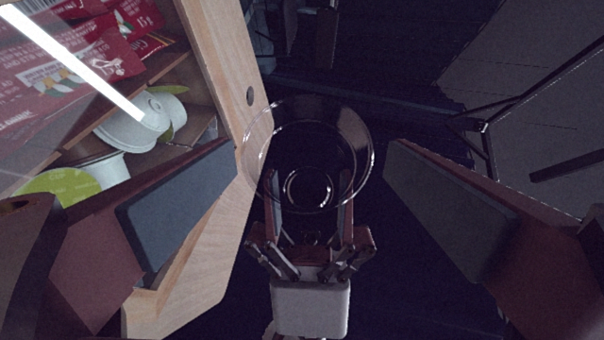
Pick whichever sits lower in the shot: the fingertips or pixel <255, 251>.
Pixel <255, 251>

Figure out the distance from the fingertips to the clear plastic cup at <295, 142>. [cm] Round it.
4 cm

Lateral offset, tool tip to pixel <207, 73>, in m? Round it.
Left: 0.10 m

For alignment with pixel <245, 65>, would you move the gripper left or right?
Left

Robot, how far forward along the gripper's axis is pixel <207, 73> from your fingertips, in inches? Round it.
4 in

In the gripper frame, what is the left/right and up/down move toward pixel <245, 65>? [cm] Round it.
Left: 15 cm / up: 8 cm

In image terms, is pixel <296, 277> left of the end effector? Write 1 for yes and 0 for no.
1

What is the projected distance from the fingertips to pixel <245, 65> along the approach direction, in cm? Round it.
39 cm

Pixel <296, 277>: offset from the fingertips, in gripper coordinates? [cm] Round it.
Left: 1 cm / down: 14 cm / forward: 2 cm

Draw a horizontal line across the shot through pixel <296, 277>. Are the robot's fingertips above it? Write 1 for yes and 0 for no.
1

